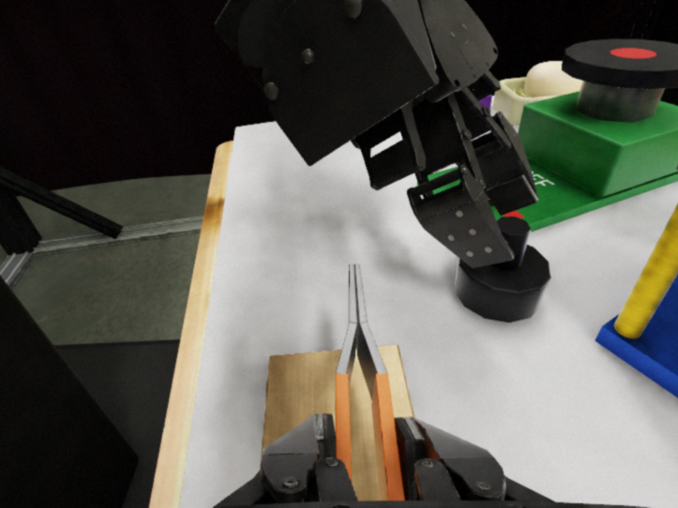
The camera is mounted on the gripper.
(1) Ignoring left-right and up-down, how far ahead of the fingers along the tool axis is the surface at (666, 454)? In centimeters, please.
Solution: 6.2 centimeters along the approach axis.
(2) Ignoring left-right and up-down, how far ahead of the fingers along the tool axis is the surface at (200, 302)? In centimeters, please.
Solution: 19.3 centimeters along the approach axis.
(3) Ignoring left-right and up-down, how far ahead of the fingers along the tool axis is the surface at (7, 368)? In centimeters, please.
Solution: 21.6 centimeters along the approach axis.
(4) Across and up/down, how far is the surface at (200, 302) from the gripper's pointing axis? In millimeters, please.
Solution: Go 121 millimeters left and 42 millimeters up.
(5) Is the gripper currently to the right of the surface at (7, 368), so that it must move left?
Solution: yes
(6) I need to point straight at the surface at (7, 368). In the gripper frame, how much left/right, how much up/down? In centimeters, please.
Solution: To line the gripper up with the surface at (7, 368) in its own frame, it should move 29.4 centimeters left and 1.6 centimeters down.
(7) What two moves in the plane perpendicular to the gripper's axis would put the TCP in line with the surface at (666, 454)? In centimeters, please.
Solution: The gripper should go 15.4 centimeters right and 2.5 centimeters down.
